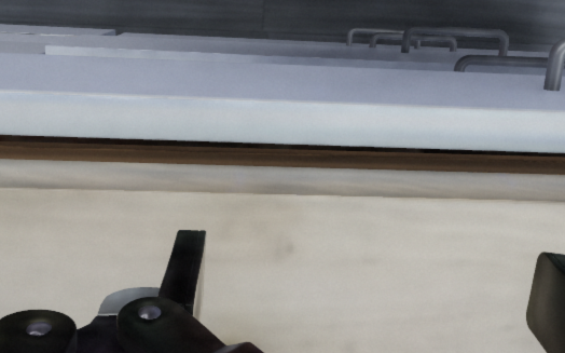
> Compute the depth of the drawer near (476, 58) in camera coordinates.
Roughly 464 mm.
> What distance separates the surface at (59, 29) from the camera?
Roughly 832 mm.
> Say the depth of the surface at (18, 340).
Roughly 102 mm.
